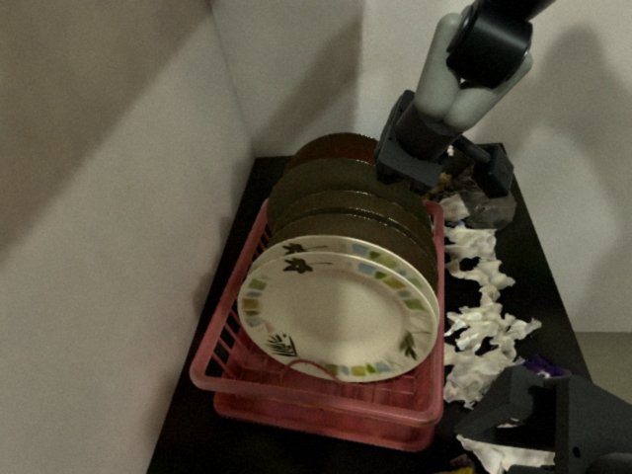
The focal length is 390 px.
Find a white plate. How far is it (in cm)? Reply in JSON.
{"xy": [314, 292], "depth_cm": 48.5}
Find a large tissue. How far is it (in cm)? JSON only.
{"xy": [484, 241], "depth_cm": 68.0}
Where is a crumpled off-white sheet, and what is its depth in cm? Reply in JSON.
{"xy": [499, 353], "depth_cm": 54.6}
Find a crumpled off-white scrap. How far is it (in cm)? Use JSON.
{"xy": [480, 321], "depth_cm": 58.3}
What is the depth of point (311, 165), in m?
0.51
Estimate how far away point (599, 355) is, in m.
1.38
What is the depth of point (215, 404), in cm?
56.0
